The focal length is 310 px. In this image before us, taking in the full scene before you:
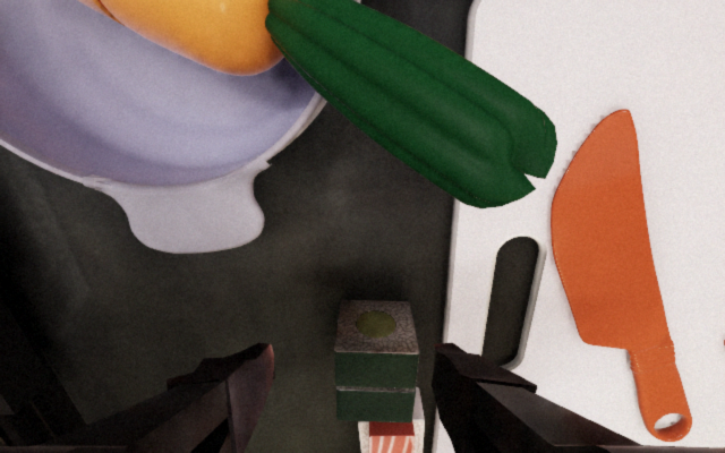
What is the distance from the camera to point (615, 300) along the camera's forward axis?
15.1 centimetres

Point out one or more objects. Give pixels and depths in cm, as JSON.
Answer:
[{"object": "orange knife", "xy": [631, 314], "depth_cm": 15.4}, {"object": "green block", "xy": [390, 403], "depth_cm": 14.3}, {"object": "sushi slice", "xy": [360, 357], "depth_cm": 13.2}]

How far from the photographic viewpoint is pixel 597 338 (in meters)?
0.160

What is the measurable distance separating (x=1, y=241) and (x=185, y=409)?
17.3cm

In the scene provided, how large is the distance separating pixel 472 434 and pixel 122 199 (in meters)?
0.112

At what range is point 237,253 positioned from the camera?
0.509 feet

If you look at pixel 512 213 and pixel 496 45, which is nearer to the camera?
pixel 496 45

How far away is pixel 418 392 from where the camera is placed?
185mm

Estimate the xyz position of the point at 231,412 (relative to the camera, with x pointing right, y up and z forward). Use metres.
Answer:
(-0.033, -0.047, 0.079)

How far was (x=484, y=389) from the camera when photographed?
0.231 feet

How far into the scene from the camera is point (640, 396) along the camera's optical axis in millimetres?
175

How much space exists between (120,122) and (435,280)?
14.7 centimetres

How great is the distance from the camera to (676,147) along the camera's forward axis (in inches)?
4.98

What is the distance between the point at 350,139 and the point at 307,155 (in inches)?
0.78

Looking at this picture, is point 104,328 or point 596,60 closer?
point 596,60

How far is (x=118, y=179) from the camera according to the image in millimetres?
91

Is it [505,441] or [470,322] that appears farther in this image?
[470,322]

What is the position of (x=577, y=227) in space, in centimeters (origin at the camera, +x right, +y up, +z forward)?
(9.4, 0.0, 13.7)
